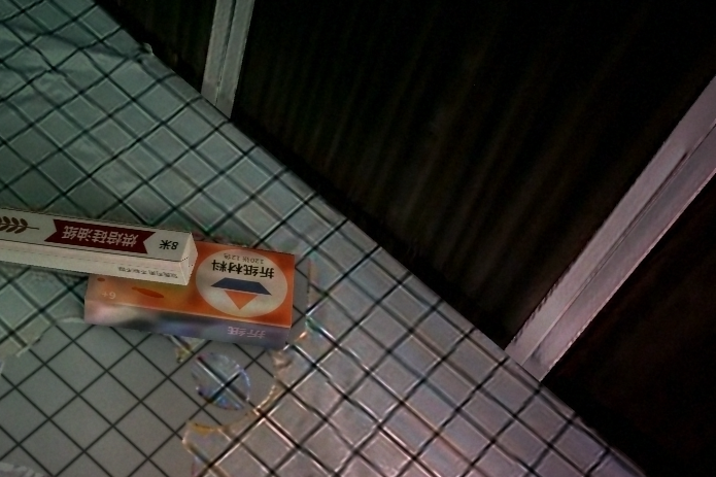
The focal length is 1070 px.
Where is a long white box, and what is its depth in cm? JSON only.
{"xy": [19, 226], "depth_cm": 107.5}
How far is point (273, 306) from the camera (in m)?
1.105
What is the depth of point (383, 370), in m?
1.147
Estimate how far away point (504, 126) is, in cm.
115.6
